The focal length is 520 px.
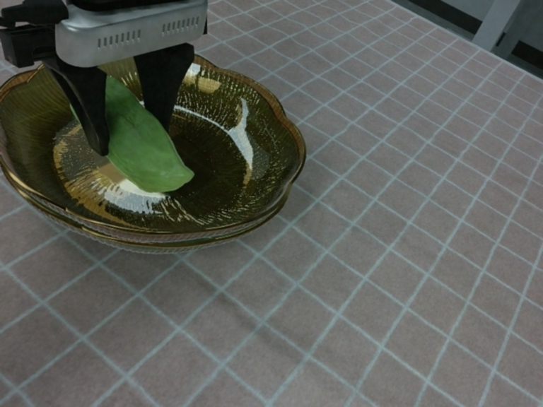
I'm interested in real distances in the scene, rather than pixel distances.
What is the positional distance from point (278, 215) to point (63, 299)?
0.618 ft

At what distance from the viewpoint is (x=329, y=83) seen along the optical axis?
63.7cm

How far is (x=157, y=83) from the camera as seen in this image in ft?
1.269

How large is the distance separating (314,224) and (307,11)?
43.6 centimetres

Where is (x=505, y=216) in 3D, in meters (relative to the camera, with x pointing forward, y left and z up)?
(0.537, -0.244, -0.014)

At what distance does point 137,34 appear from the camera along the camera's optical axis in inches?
10.59

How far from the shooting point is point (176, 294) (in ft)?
1.221

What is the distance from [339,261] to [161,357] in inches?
6.71

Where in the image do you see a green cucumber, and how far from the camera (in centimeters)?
(148, 157), 36.1 centimeters

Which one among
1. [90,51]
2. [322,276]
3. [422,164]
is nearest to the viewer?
[90,51]

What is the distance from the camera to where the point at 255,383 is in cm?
34.0

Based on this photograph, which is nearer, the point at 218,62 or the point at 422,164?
the point at 422,164

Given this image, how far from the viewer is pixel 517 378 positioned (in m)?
0.396

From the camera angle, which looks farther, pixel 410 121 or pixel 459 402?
pixel 410 121

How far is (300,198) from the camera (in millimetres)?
478

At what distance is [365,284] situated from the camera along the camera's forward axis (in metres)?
0.424

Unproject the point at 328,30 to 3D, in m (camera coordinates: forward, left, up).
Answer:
(0.743, -0.082, 0.249)

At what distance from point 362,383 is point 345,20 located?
1.935ft
